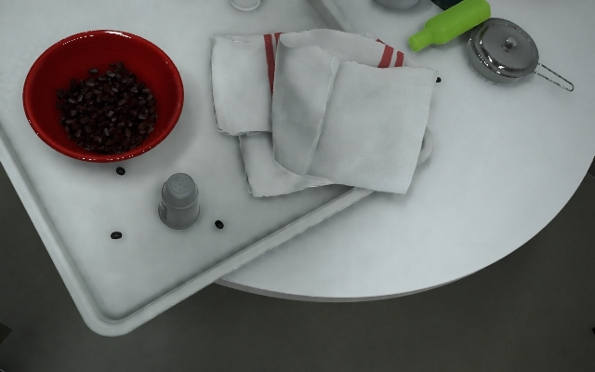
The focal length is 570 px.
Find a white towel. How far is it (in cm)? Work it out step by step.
Position in the image: (376, 136)
Endpoints: (273, 94), (427, 121)
Apparent size = sqrt((427 - 273)**2 + (121 - 94)**2) = 156 px
Actual size ~ 18.4 cm
Distance = focal length * actual size / apparent size = 570 * 18.4 / 156 = 67.2 cm
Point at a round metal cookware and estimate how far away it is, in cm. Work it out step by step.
Position in the image: (499, 35)
Endpoints: (482, 24), (530, 72)
Apparent size = sqrt((530 - 482)**2 + (72 - 24)**2) = 68 px
Actual size ~ 9.6 cm
Distance = focal length * actual size / apparent size = 570 * 9.6 / 68 = 80.5 cm
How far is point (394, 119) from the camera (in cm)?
66.5
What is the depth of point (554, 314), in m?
1.491
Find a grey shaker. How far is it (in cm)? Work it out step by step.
Position in the image: (175, 214)
Endpoints: (159, 201), (198, 201)
Apparent size = 198 - 159 = 39 px
Actual size ~ 3.9 cm
Distance = focal length * actual size / apparent size = 570 * 3.9 / 39 = 57.0 cm
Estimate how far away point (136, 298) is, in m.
0.584
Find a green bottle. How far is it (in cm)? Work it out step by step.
Position in the image: (433, 28)
Endpoints: (410, 45), (488, 2)
Apparent size = sqrt((488 - 410)**2 + (45 - 2)**2) = 89 px
Actual size ~ 12.3 cm
Distance = focal length * actual size / apparent size = 570 * 12.3 / 89 = 78.8 cm
